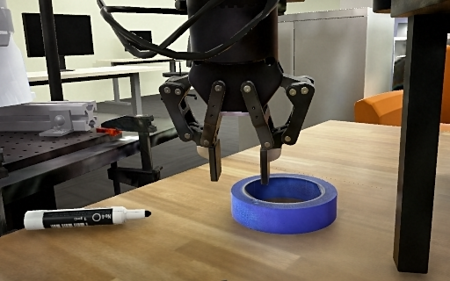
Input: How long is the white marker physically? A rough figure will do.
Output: 12cm
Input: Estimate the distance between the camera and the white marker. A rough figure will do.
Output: 39cm
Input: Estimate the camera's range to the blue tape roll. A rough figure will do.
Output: 37cm
